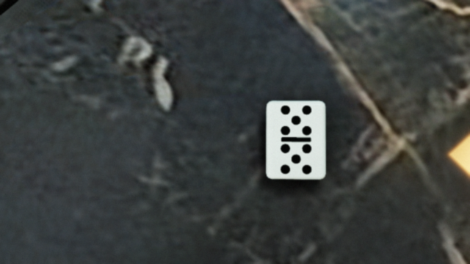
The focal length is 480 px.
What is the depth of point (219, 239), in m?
0.19
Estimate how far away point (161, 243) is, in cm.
18.9
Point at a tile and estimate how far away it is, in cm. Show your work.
Position in the image: (285, 132)
Endpoints: (295, 100), (295, 179)
Size in the image = 179 − 100 = 79 px
Real size ≈ 2.9 cm
Distance from the camera = focal length × real size ÷ size in the image = 480 × 2.9 ÷ 79 = 17.6 cm
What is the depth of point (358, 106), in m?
0.19
